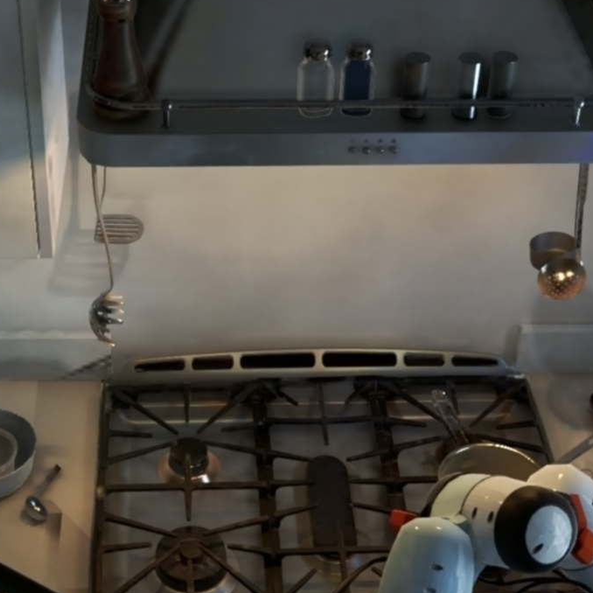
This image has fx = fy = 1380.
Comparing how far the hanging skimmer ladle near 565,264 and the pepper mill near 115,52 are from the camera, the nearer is the pepper mill.
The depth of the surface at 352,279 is 2.49 meters.
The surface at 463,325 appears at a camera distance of 2.57 meters.
